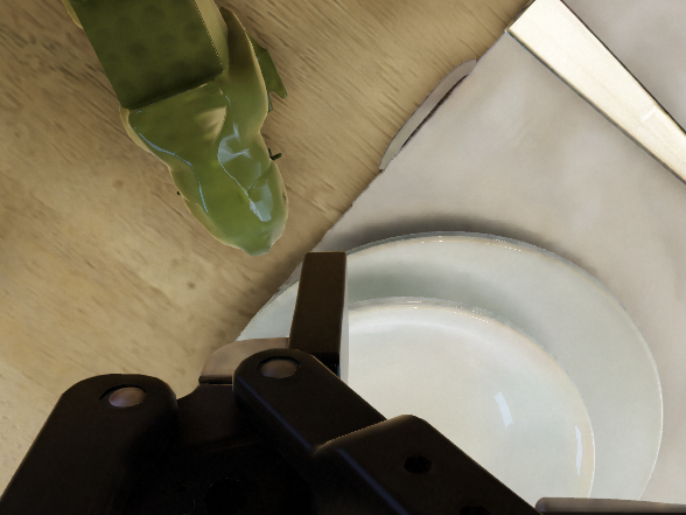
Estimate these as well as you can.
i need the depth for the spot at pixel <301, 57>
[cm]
32.1 cm
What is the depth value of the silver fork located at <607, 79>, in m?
0.320 m
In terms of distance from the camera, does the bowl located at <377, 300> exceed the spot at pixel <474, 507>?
Yes
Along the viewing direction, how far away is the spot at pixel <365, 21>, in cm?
31.7 cm
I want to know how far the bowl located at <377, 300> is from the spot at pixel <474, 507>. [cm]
22.4 cm
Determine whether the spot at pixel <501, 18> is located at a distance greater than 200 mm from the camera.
Yes
